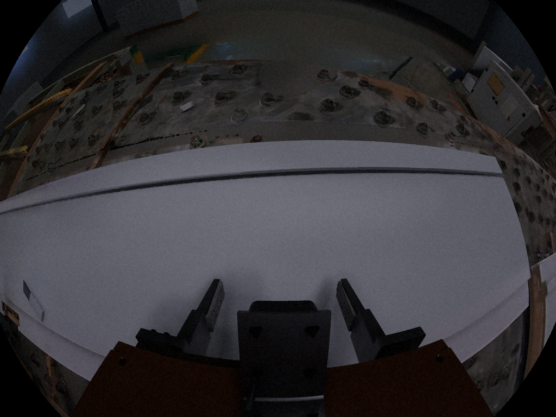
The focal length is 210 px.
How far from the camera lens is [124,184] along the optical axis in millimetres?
203

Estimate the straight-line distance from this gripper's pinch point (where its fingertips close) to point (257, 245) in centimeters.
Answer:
4.9

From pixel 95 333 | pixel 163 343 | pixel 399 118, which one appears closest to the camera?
pixel 163 343

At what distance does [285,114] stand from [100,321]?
1.287 ft

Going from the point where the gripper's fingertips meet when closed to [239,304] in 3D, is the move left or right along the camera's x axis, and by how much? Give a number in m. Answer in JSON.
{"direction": "left", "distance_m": 0.034}

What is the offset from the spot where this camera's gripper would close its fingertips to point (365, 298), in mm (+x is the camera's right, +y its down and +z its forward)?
(75, 19, 15)

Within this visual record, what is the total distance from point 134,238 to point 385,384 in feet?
0.763

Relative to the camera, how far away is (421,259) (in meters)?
0.172

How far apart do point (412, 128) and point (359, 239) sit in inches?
11.84

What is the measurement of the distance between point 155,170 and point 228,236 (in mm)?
124

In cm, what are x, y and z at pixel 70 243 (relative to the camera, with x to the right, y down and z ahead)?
(-27.6, 4.7, 17.3)

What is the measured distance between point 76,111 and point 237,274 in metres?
0.760

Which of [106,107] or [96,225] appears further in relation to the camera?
[106,107]

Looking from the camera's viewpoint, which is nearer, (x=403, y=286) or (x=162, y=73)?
(x=403, y=286)

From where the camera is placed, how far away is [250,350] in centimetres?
5.1

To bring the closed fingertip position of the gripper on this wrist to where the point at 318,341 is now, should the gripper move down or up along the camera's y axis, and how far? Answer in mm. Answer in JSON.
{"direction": "up", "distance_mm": 21}

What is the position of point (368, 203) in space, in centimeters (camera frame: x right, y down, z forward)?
(9.2, -0.5, 19.7)

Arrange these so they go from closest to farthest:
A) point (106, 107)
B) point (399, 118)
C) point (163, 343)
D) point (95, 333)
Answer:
point (163, 343) → point (95, 333) → point (399, 118) → point (106, 107)

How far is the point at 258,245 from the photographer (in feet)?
0.590

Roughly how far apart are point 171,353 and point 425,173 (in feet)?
0.993

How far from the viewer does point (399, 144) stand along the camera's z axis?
22.7 centimetres

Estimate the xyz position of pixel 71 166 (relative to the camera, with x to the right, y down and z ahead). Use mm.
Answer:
(-465, -93, 292)

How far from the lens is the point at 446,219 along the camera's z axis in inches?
7.45

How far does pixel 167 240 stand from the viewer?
0.180 meters

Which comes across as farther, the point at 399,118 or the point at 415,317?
the point at 399,118

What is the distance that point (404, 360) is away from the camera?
5.8 cm

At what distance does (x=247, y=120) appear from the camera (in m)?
0.317
